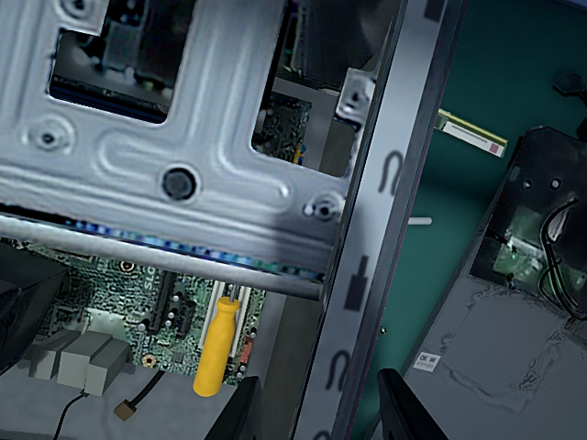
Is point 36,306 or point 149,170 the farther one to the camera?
point 36,306

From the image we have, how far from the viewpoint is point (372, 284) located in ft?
0.344

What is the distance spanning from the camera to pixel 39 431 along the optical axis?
0.783 feet

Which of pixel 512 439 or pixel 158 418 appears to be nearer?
pixel 158 418

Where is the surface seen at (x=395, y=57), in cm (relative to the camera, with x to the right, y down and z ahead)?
(3.3, -5.2, 9.4)

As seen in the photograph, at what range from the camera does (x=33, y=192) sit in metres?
0.095

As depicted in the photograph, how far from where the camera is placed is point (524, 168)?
10.32 inches

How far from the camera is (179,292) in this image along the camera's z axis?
0.233 meters

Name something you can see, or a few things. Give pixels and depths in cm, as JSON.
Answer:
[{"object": "memory stick", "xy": [477, 139], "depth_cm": 27.5}, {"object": "yellow screwdriver", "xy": [213, 377], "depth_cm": 21.5}, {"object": "black flat electronic box", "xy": [503, 252], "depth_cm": 25.8}]

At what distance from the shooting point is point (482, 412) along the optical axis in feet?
0.967

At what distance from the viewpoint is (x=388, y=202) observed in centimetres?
9.8

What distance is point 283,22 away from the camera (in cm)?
15.0

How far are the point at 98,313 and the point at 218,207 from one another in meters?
0.195

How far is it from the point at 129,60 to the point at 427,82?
0.440 feet

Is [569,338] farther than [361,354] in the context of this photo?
Yes

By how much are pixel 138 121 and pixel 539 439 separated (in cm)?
45.7

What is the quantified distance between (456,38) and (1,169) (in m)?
0.156

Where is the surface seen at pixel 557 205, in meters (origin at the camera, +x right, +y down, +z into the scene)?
(0.234, -0.013, 0.261)
